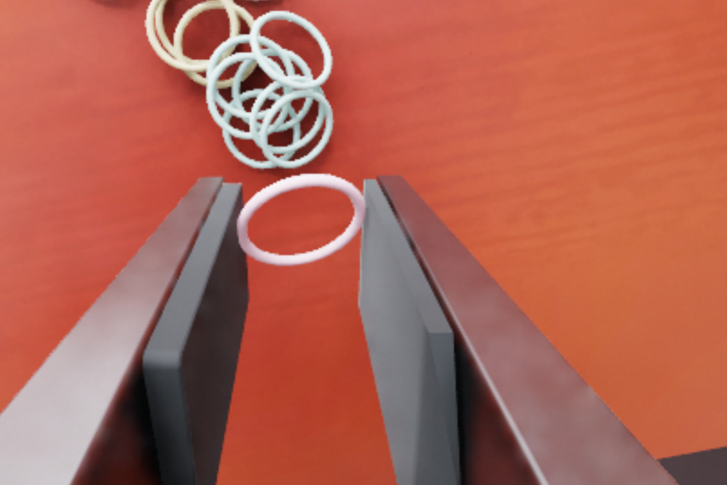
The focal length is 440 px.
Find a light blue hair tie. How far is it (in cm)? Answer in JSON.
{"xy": [326, 53], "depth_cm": 10.7}
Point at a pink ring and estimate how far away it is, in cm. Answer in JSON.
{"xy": [243, 223], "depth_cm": 6.5}
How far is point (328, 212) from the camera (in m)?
0.124
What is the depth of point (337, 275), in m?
0.131
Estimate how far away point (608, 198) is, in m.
0.127
